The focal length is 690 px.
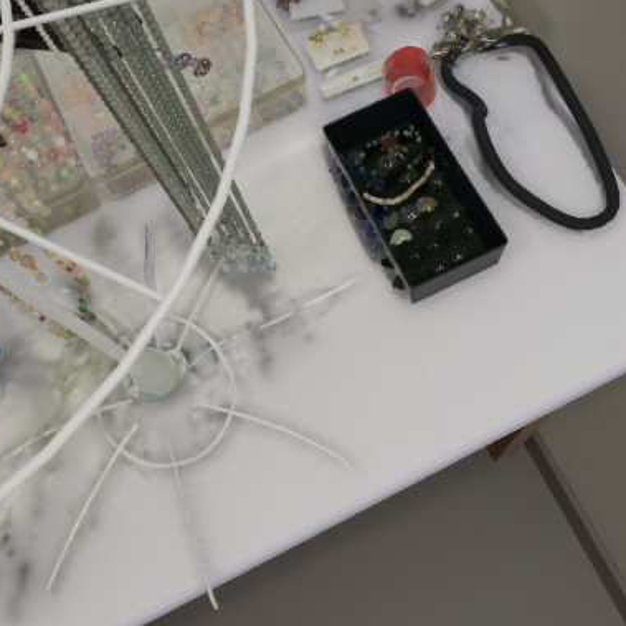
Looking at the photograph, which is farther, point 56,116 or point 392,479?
point 392,479

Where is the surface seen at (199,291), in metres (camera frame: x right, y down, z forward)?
(-0.080, -0.015, 0.493)

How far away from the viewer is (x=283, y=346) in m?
0.47

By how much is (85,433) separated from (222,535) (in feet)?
0.38

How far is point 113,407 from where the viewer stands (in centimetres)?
46.0

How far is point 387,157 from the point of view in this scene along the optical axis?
492 mm

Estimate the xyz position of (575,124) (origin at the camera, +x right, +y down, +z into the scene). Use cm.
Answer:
(19.6, -14.0, 49.6)

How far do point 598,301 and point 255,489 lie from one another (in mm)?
257

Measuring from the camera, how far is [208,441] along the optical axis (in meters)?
0.46

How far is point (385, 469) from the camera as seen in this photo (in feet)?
1.43

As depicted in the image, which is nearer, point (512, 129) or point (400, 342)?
point (400, 342)

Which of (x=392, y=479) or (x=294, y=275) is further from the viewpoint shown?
(x=294, y=275)

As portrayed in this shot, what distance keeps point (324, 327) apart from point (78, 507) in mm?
195

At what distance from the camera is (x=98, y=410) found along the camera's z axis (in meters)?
0.46

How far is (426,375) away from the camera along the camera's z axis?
1.478ft

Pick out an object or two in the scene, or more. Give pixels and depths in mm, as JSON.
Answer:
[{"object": "black cord necklace", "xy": [504, 40], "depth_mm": 509}, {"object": "jewellery stand", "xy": [157, 364], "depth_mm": 429}]

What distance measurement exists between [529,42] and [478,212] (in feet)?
0.49

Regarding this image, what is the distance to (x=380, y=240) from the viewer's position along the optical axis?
467 millimetres
